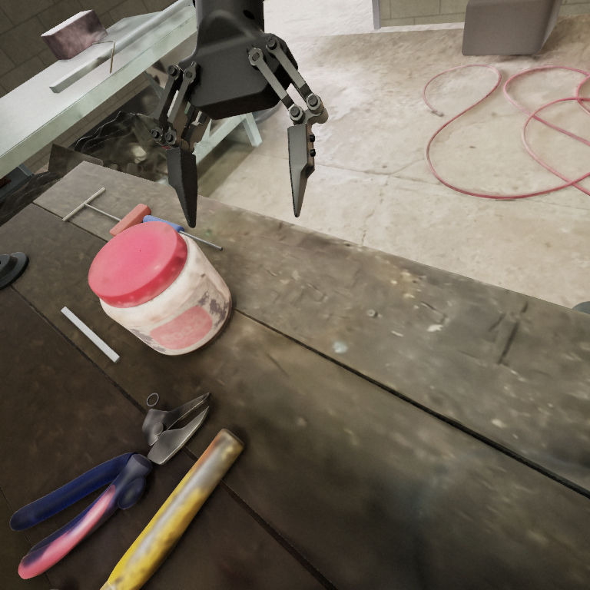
| shallower of the yellow handled hammer at 216,459 and the red cord at 582,189 | The yellow handled hammer. |
| z offset pixel 527,149 from the flat metal strip at 74,317 | 44.3 inches. |
| nearer item, pixel 161,282 vs pixel 12,319 | Pixel 161,282. |
| sensor-to-blue handled pliers at 134,467 distance | 12.3 inches. |
